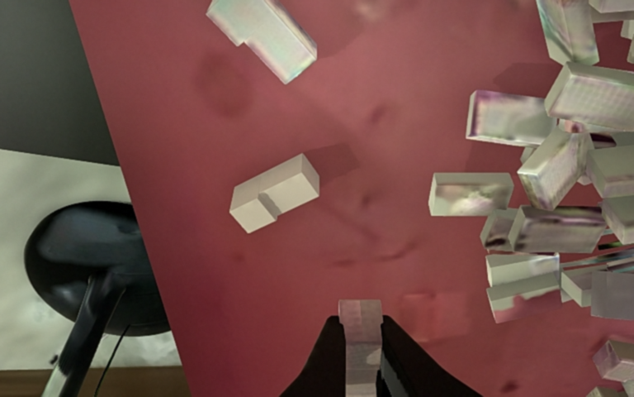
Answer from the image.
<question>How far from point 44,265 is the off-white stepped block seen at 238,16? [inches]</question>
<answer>~44.9 inches</answer>
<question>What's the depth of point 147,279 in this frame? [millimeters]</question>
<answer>Roughly 1112 millimeters from the viewpoint.</answer>
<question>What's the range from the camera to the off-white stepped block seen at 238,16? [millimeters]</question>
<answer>Estimated at 117 millimeters.</answer>
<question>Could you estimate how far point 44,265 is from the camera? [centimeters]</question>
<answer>Roughly 110.1 centimeters.</answer>
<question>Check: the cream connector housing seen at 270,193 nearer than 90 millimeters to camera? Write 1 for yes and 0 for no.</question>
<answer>0</answer>
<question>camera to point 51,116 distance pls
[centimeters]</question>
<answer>That's 66.6 centimeters.</answer>
